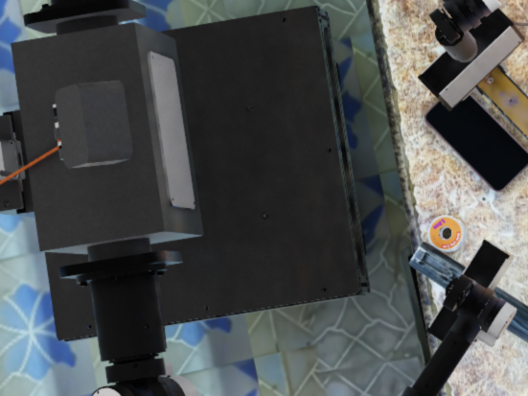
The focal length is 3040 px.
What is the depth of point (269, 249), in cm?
522.7
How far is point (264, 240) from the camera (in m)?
5.230
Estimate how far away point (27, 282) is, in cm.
565.9
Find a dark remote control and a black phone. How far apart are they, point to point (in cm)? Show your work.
Dark remote control: pixel (435, 261), depth ≈ 446.1 cm
Black phone: pixel (469, 135), depth ≈ 452.4 cm
Difference across the image ≈ 18.9 cm
Depth difference = 452.4 − 446.1 = 6.3 cm
Distance = √(difference across the image² + depth difference²) = √(18.9² + 6.3²) = 19.9 cm
